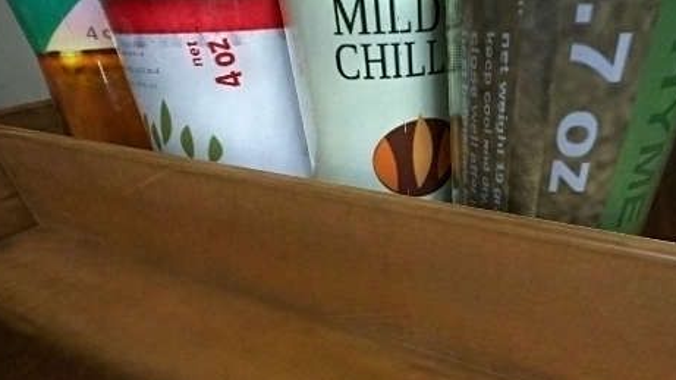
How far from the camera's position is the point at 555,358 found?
0.066 meters

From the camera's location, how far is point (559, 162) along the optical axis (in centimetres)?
5.6

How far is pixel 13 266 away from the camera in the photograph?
15.4 centimetres

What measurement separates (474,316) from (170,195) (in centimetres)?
8.8

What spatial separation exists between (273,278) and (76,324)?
2.12 inches

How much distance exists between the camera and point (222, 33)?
10.5 cm

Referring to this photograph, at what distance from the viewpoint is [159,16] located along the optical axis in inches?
4.10

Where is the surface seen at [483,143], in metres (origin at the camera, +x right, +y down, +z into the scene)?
(0.028, -0.009, 0.066)

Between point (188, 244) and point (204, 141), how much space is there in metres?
0.031

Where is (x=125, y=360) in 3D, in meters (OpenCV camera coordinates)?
(-0.048, 0.041, 0.104)

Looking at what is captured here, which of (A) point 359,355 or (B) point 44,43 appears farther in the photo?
(B) point 44,43

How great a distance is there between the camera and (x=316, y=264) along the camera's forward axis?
0.312 ft

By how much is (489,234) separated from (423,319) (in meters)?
0.030

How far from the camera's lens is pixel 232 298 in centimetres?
11.8

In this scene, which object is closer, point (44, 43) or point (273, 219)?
point (273, 219)

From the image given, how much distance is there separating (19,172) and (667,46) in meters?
0.196

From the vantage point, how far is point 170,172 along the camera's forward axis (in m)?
0.111

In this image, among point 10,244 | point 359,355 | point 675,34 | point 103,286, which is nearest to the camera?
point 675,34

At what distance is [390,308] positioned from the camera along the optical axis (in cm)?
8.7

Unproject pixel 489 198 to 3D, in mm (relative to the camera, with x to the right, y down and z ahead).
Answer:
(31, 2, 70)

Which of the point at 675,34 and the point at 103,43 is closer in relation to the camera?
the point at 675,34

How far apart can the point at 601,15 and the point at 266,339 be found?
9.9 centimetres

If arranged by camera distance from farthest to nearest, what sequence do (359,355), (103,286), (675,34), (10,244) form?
(10,244), (103,286), (359,355), (675,34)
